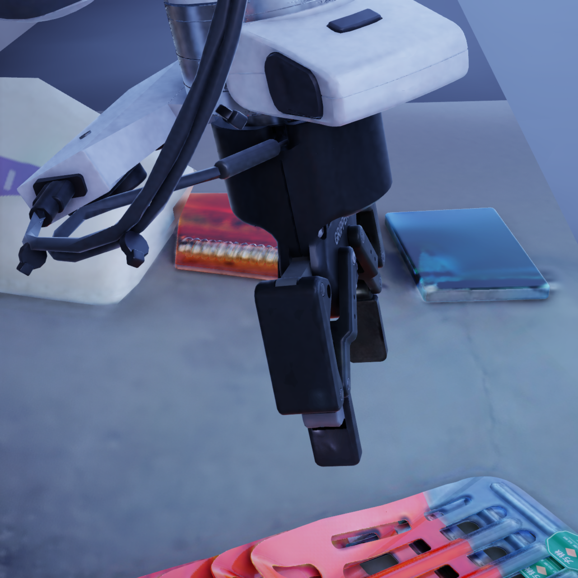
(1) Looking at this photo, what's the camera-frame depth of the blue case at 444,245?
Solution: 188.0 centimetres
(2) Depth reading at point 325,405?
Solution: 42.8 centimetres
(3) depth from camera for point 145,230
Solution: 166.9 centimetres
